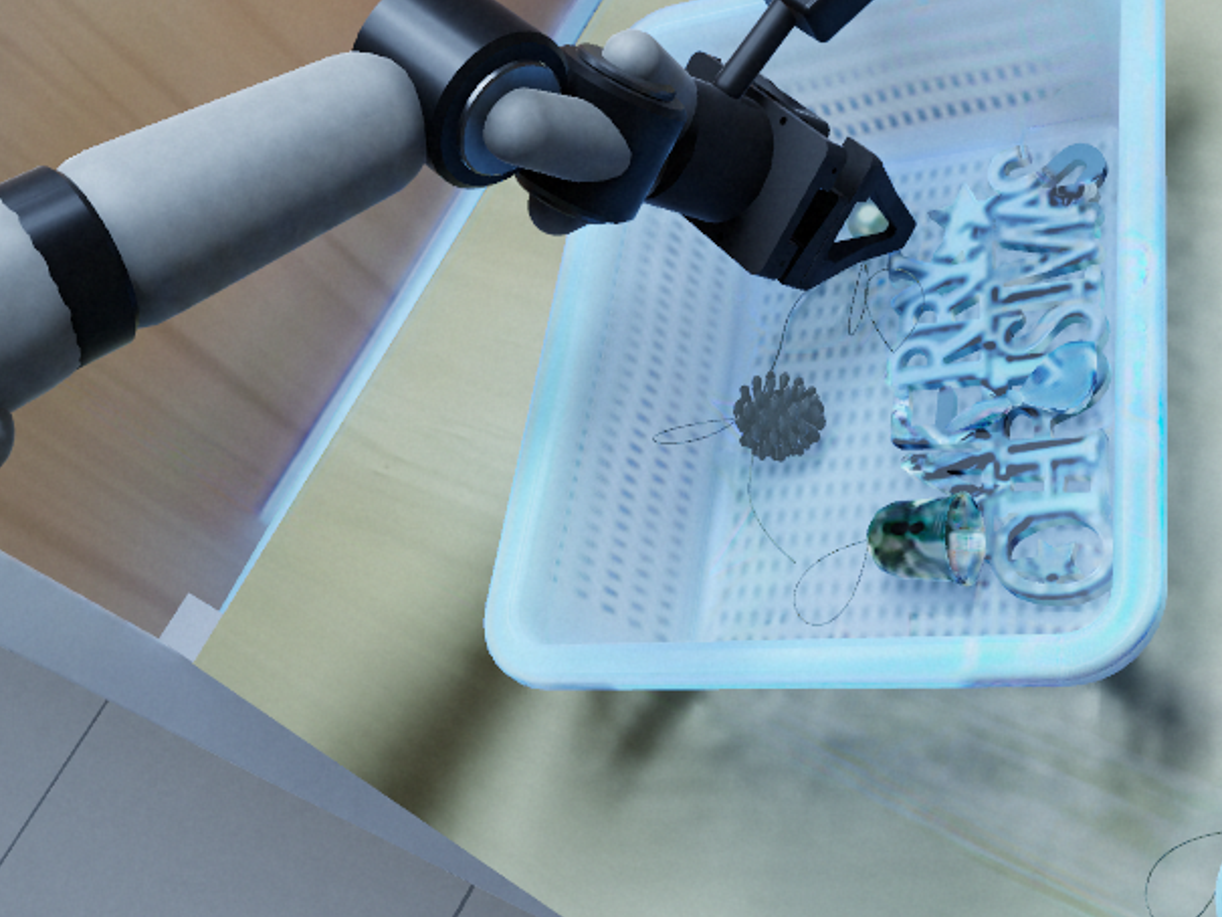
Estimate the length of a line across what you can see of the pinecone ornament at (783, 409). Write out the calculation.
Actual size ≈ 3.7 cm
Edge pixels: (747, 446), (805, 388)
Size in the image = √((805 - 747)² + (446 - 388)²) = 82 px
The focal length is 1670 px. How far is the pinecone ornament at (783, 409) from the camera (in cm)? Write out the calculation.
Depth = focal length × actual size / size in the image = 1670 × 3.7 / 82 = 75.4 cm
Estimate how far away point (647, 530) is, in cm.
73.9
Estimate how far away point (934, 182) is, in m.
0.811
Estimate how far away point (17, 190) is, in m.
0.517
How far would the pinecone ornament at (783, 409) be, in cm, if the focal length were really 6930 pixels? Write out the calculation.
Depth = focal length × actual size / size in the image = 6930 × 3.7 / 82 = 312.7 cm
